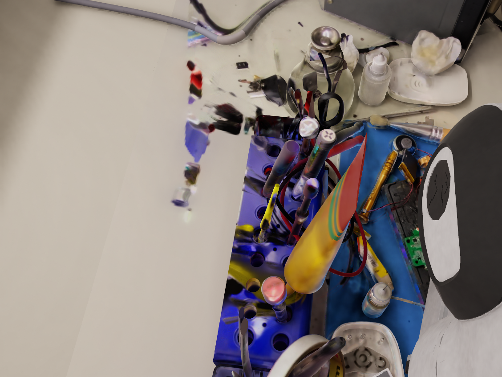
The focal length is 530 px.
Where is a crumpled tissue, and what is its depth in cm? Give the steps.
Position in the image: (431, 53)
Edges: (411, 48), (456, 58)
Size in the image = sqrt((456 - 411)^2 + (58 - 48)^2) = 46 px
Physical size ≈ 5.6 cm
Distance from the camera = focal length * physical size / size in the image = 530 * 5.6 / 46 = 64.5 cm
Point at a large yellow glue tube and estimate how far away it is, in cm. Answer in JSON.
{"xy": [324, 232], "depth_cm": 34.1}
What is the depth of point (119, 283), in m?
0.55
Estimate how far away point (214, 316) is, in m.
0.53
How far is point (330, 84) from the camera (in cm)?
47.8
